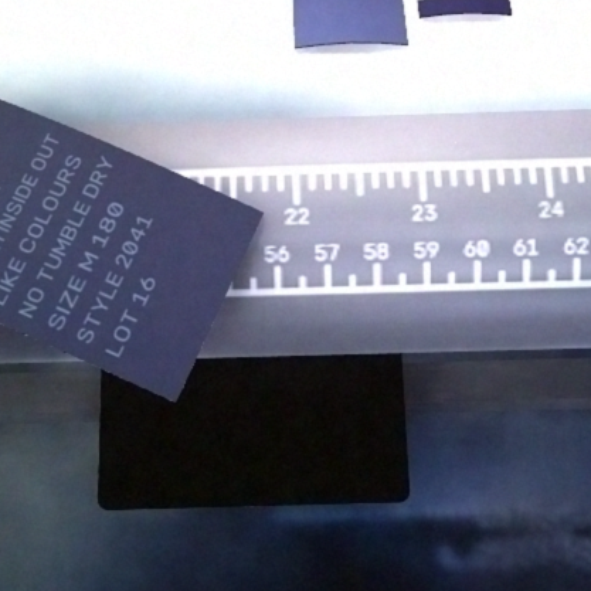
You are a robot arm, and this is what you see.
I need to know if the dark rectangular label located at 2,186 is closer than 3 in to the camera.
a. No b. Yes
a
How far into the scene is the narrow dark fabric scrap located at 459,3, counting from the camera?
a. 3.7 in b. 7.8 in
b
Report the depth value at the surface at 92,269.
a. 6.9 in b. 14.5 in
a
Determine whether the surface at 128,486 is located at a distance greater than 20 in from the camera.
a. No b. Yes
b
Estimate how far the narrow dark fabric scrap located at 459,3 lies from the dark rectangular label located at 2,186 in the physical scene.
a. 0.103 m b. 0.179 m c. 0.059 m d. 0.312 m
a
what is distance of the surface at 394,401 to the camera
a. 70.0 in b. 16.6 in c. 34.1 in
c
